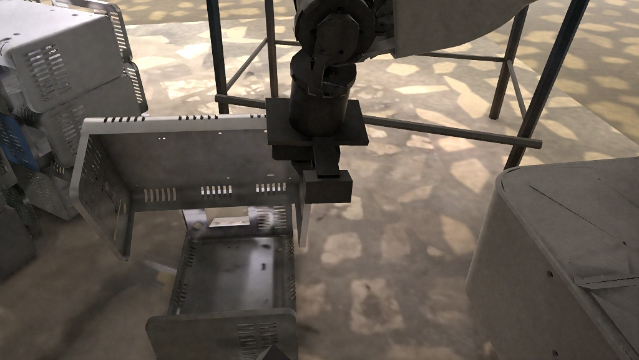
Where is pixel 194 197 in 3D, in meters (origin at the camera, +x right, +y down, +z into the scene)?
(-0.189, 0.026, 0.675)

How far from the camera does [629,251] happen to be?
44.8 cm

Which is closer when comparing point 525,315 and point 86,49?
point 525,315

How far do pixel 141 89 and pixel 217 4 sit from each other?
0.254 metres

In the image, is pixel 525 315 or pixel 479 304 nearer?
pixel 525 315

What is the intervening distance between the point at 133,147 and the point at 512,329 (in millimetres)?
512

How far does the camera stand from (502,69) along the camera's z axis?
1.091 meters

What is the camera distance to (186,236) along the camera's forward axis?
0.779 metres

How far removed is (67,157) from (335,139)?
561 mm

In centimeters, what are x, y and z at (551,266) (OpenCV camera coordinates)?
(22.5, 8.4, 43.4)

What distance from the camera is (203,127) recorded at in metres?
0.513

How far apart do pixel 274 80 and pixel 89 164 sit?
77.4 centimetres

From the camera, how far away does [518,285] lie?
0.498 metres

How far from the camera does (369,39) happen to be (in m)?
0.364

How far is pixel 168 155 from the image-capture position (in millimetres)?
596

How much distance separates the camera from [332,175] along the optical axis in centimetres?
39.8
